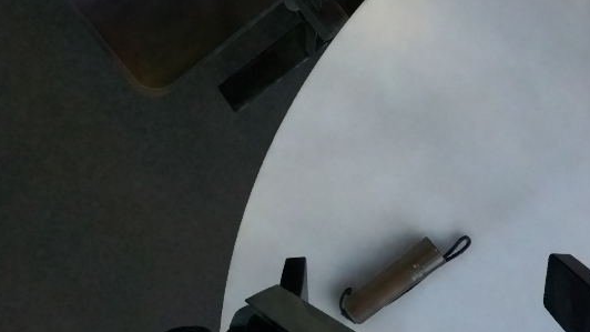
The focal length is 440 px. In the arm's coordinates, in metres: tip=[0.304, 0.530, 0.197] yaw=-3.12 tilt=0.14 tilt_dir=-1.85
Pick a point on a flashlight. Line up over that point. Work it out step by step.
Flashlight: pixel (377, 289)
Where the gripper would land: (366, 190)
Offset right in the picture: about 0.007 m
Offset up in the picture: about -0.079 m
Picture right, in the arm's axes = (cos(yaw), sin(yaw)) = (cos(-3.12), sin(-3.12)) = (-1.000, -0.022)
Picture up, in the arm's axes = (-sin(yaw), cos(yaw)) = (0.022, -1.000)
Move = offset right * picture right + offset up * picture up = 0.007 * (-1.000, -0.022) + (-0.079) * (0.022, -1.000) = (-0.009, 0.079) m
Goal = tip + move = (0.304, 0.530) + (-0.009, 0.079) = (0.295, 0.609) m
Length of the move = sqrt((-0.009)^2 + 0.079^2) = 0.080 m
Lined up to begin with (within 0.02 m)? 0.080 >= 0.02, so no
